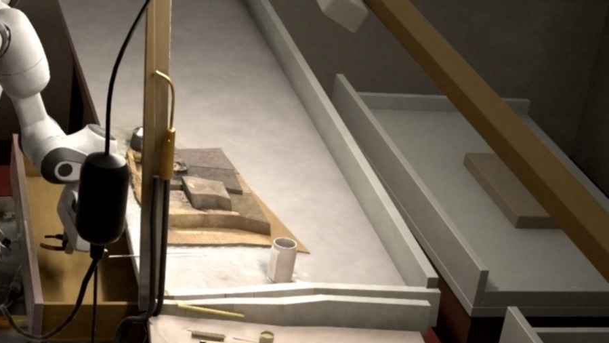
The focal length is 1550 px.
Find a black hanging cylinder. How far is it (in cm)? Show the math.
Pixel: (103, 218)
Endpoints: (77, 203), (126, 208)
Size in pixels = √((126 - 77)² + (208 - 203)²) = 49 px
Physical size ≈ 8.5 cm
Depth = focal length · physical size / size in pixels = 1550 · 8.5 / 49 = 268.9 cm
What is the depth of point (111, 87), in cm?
257.8
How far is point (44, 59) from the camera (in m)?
3.153
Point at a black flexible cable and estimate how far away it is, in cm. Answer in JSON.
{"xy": [50, 334], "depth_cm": 298.7}
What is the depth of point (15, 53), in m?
3.093
